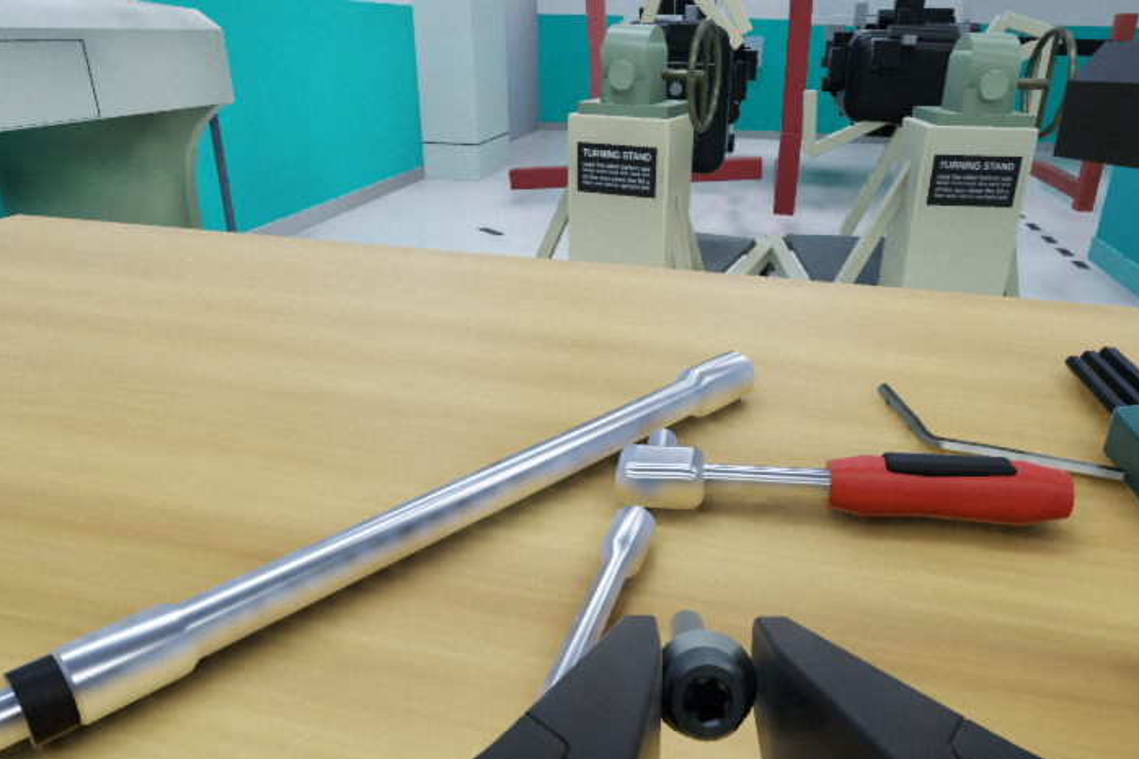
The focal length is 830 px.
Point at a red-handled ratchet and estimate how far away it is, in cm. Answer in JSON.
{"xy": [886, 495], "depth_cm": 27.1}
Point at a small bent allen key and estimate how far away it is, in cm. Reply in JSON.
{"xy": [961, 448], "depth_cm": 32.4}
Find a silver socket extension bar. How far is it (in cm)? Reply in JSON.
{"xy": [625, 552], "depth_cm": 24.1}
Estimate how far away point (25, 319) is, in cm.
44.7
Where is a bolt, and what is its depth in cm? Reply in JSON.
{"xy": [720, 670], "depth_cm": 9.5}
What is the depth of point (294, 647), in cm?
21.8
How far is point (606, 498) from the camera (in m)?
0.290
